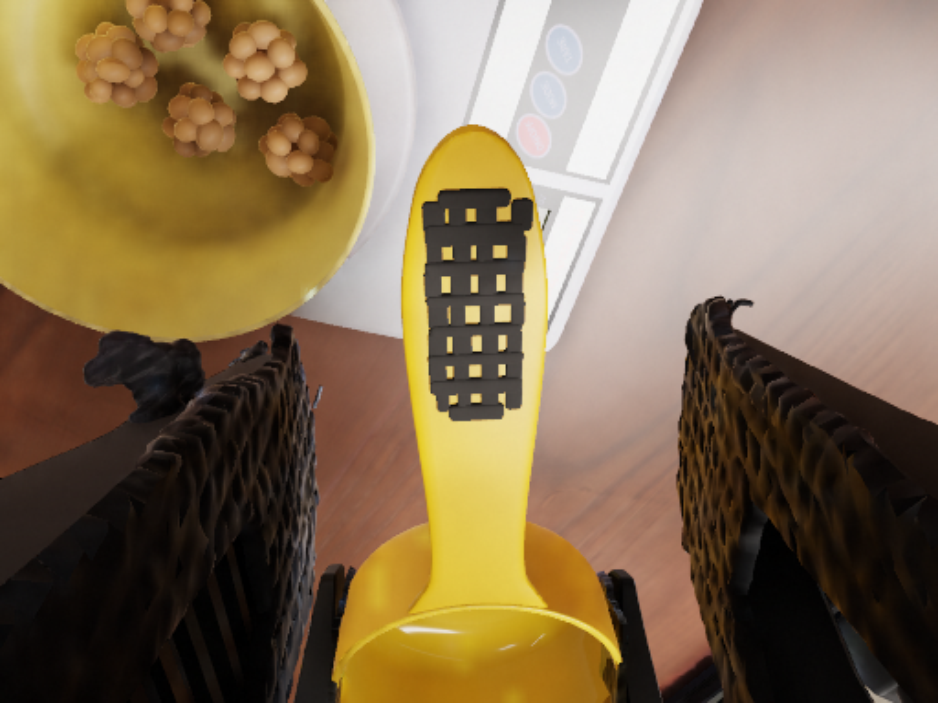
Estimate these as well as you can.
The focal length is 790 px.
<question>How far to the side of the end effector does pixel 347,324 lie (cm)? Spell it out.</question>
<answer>left five centimetres</answer>
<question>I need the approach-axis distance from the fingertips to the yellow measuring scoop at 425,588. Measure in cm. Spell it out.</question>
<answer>three centimetres</answer>
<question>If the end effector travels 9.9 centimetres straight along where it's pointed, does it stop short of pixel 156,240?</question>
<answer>yes</answer>
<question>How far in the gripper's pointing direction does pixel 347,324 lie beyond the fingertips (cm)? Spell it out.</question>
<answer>eighteen centimetres</answer>
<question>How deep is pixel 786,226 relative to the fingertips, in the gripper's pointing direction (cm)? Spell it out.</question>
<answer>twenty centimetres</answer>
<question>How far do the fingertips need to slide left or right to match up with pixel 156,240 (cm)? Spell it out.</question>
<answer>left ten centimetres</answer>
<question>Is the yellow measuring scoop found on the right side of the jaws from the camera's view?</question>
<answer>no</answer>
